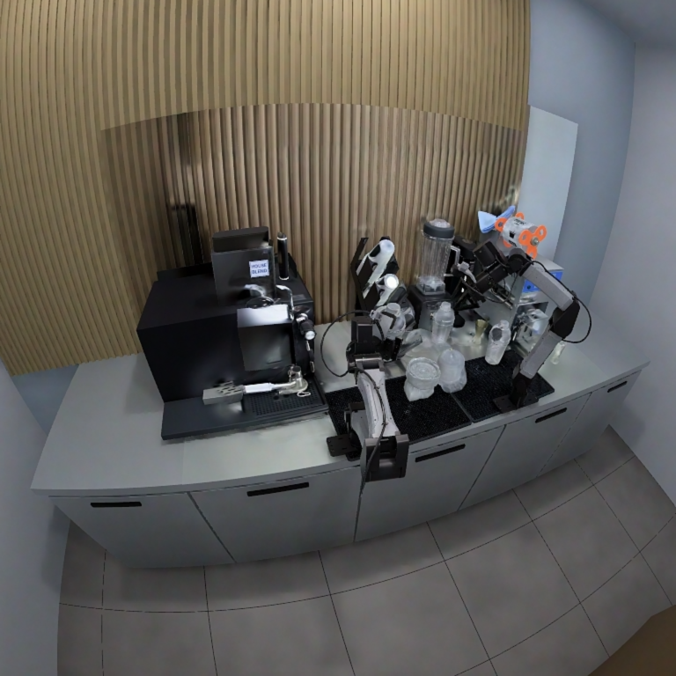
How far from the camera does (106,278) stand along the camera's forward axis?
115.9 centimetres

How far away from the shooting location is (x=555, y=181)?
153.8 centimetres

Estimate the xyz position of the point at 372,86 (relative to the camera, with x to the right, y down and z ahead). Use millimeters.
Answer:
(132, -953, 1057)

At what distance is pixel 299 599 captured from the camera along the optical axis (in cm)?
128.6

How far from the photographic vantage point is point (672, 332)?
151.3cm

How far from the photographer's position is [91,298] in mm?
1165

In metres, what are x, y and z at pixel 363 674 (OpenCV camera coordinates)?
(0.112, 1.458, 0.975)

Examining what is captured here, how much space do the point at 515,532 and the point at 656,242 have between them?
208.0 cm

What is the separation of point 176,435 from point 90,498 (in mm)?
407

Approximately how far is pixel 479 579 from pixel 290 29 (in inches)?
99.25

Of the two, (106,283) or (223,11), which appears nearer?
(223,11)

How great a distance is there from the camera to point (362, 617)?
1.216m

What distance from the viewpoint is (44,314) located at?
1.110 m

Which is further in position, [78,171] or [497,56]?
[497,56]

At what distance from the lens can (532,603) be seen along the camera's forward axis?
1169mm

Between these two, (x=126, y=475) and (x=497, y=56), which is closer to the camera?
(x=126, y=475)

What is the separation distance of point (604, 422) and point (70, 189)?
9.523ft
